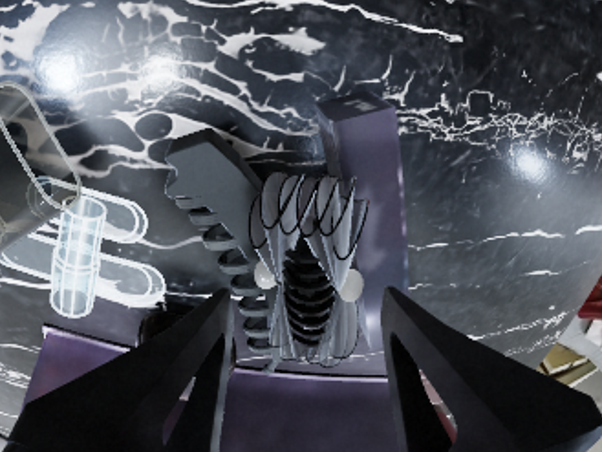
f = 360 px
The smoky grey plastic holder located at (30, 180) is how far from the camera (cm)? No need to be exact. Leave out the unit. 9
Pixel (238, 236) is how far from the camera (cm)? No need to be exact. Leave out the unit. 12
The clear plastic clip located at (130, 282) is how far from the camera (cm)? No need to be exact. Leave out the unit. 14
Pixel (332, 436) is how far from the camera (cm)? No need to be exact. Leave out the unit. 17
Pixel (313, 377) is how far from the camera (cm)? No need to be exact. Leave out the unit. 20
Pixel (379, 447) is how far from the camera (cm)? No need to be exact. Leave out the unit. 18
What's the z-distance of pixel (152, 357) from the camera (cm)? No need to be exact. Leave out the unit. 7
Camera-to-pixel (194, 440) range (cm)? No need to be exact. Leave out the unit. 9
